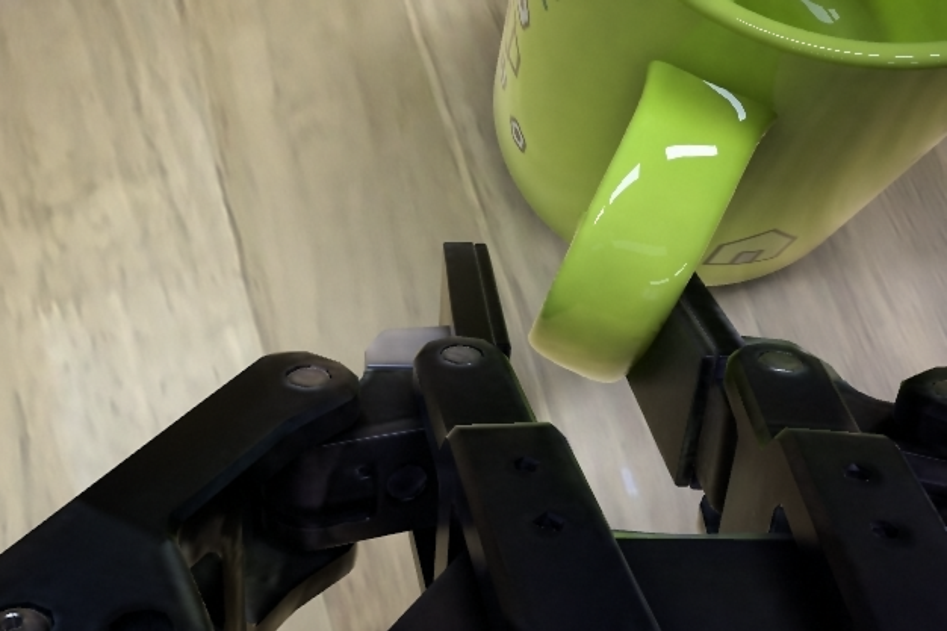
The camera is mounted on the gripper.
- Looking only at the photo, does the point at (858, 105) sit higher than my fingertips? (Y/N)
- Y.
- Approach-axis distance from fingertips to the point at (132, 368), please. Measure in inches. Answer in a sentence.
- To be level with the point at (132, 368), the gripper must still advance 1.4 inches.
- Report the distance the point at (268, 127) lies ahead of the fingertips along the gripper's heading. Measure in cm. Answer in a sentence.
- The approach depth from the fingertips to the point at (268, 127) is about 7.3 centimetres.
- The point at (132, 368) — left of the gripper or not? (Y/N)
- Y
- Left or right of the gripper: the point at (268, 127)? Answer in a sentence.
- With the gripper as reference, the point at (268, 127) sits to the left.
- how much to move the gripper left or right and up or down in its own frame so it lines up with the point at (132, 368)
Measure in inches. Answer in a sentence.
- The sideways and vertical offset from the gripper's axis to the point at (132, 368) is 3.2 inches to the left and 1.3 inches down.
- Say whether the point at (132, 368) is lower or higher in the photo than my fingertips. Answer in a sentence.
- In the photo, the point at (132, 368) appears lower than the fingertips.
